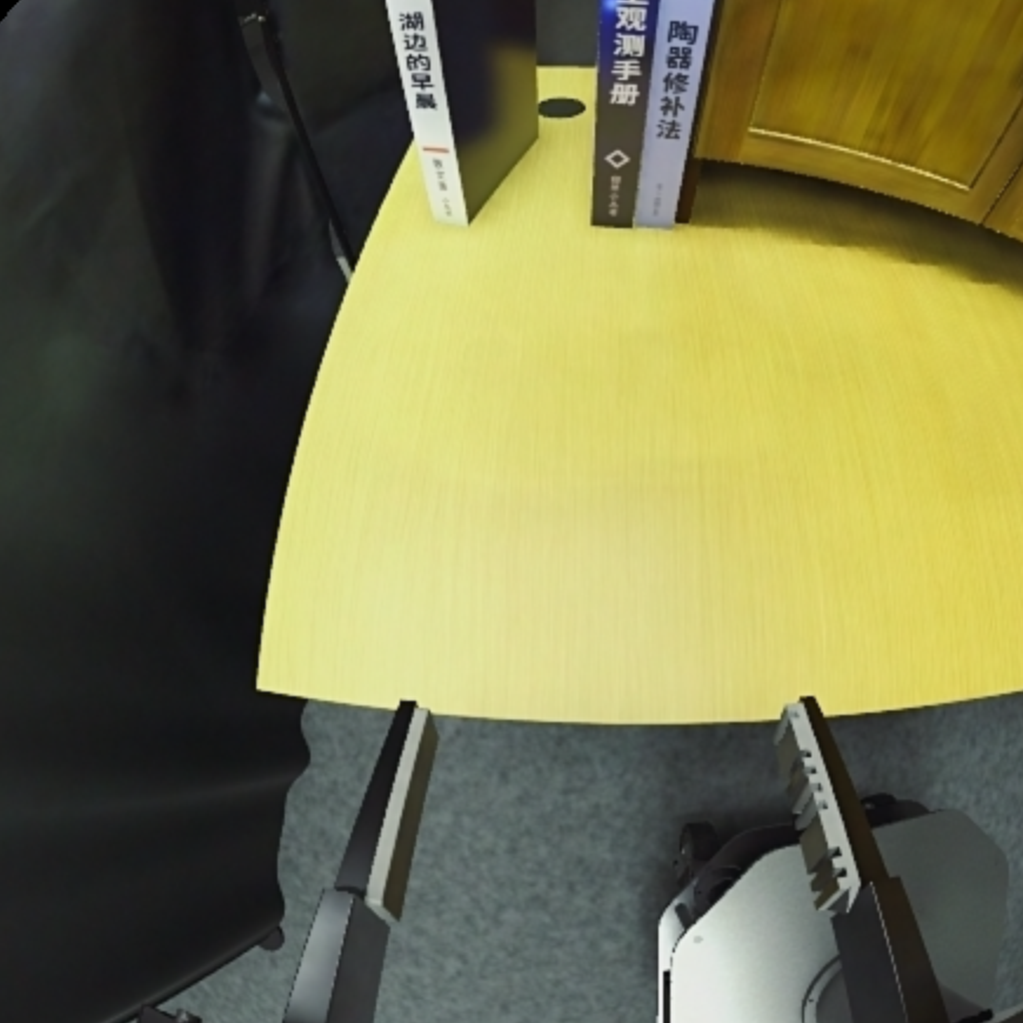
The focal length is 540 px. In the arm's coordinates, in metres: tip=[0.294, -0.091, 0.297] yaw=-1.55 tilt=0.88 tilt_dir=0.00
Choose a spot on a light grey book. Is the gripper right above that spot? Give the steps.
Light grey book: at (680, 27)
Spot straight below the gripper: (589, 711)
Error right in the image ≈ 0.057 m
Error up in the image ≈ 0.390 m
Image right, in the arm's axes = (cos(yaw), sin(yaw)) = (cos(-1.55), sin(-1.55)) = (0.021, -1.000)
Image up, in the arm's axes = (-sin(yaw), cos(yaw)) = (1.000, 0.021)
Move = error right × image right + error up × image up = 0.057 × (0.021, -1.000) + 0.390 × (1.000, 0.021) = (0.391, -0.049) m
New position = tip + move = (0.294, -0.091) + (0.391, -0.049) = (0.685, -0.140) m
Length of the move = √(0.391² + (-0.049)²) = 0.394 m
Lined up (within 0.02 m)? 0.394 ≥ 0.02, so no
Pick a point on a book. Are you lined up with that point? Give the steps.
Book: at (466, 22)
Spot straight below the gripper: (589, 711)
Error right in the image ≈ -0.091 m
Error up in the image ≈ 0.434 m
Image right, in the arm's axes = (cos(yaw), sin(yaw)) = (cos(-1.55), sin(-1.55)) = (0.021, -1.000)
Image up, in the arm's axes = (-sin(yaw), cos(yaw)) = (1.000, 0.021)
Move = error right × image right + error up × image up = -0.091 × (0.021, -1.000) + 0.434 × (1.000, 0.021) = (0.432, 0.100) m
New position = tip + move = (0.294, -0.091) + (0.432, 0.100) = (0.726, 0.009) m
Length of the move = √(0.432² + 0.100²) = 0.443 m
Lined up (within 0.02 m)? 0.443 ≥ 0.02, so no
